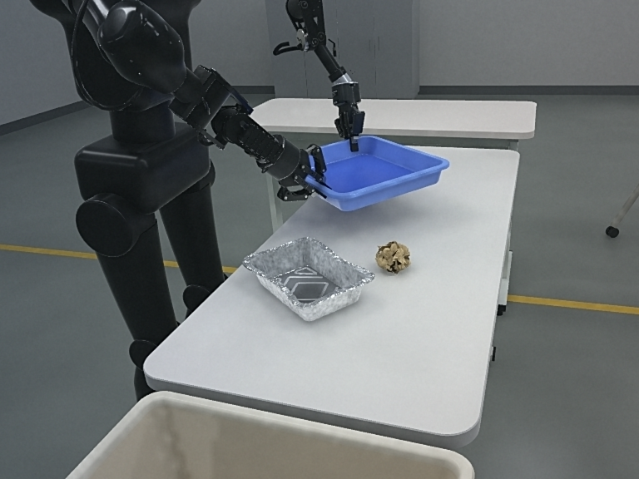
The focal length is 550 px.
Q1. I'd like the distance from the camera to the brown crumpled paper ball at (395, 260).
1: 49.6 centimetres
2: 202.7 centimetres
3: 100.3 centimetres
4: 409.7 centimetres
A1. 3

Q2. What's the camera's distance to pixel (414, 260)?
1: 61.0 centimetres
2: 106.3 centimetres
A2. 2

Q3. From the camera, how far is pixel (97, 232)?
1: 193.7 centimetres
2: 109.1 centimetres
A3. 2

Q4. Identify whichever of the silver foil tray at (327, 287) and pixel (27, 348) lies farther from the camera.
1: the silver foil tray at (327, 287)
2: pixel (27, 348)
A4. 2

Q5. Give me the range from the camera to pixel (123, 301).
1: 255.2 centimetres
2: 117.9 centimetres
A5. 2

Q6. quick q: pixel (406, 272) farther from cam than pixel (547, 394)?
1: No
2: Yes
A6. 1

